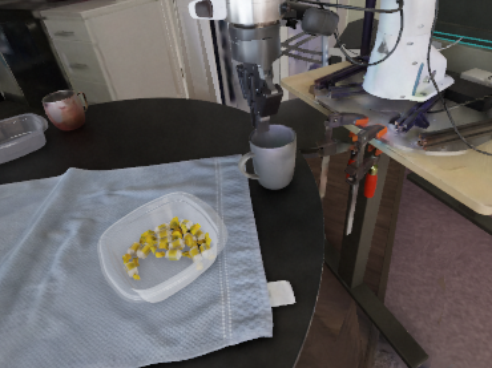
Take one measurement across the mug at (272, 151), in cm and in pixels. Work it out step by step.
Real size ≈ 12.4 cm
Edge pixels: (259, 183), (284, 125)
Size in pixels = √((284 - 259)² + (183 - 125)²) = 63 px
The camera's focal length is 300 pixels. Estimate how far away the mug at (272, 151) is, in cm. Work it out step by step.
Distance from the camera = focal length × real size / size in pixels = 300 × 12.4 / 63 = 59.0 cm
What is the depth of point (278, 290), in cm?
42.9
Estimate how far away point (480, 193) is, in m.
0.53
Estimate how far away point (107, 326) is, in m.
0.40
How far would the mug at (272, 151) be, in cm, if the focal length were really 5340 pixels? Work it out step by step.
Distance from the camera = focal length × real size / size in pixels = 5340 × 12.4 / 63 = 1051.0 cm
